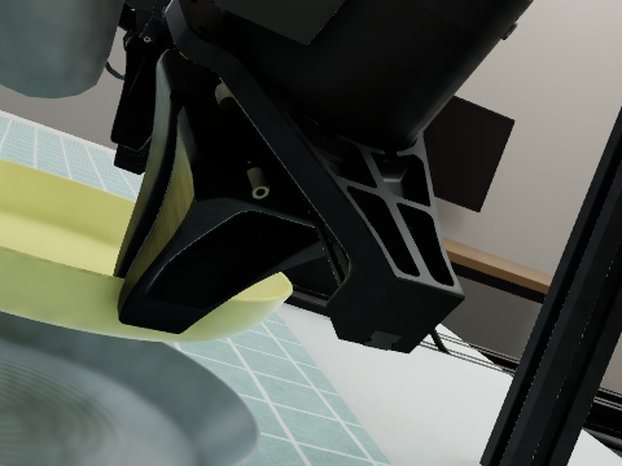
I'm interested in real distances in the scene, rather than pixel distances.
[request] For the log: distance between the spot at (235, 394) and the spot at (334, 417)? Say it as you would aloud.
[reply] One hundred twenty-three millimetres.
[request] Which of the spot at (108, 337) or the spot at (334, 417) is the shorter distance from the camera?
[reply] The spot at (108, 337).
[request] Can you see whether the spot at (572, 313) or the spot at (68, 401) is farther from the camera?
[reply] The spot at (572, 313).
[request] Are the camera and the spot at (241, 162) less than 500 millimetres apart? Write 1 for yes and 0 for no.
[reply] 1
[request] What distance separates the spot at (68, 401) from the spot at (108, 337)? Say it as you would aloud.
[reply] Fifty-six millimetres.
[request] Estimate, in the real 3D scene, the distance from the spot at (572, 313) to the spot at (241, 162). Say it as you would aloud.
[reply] Two hundred eighty-six millimetres.
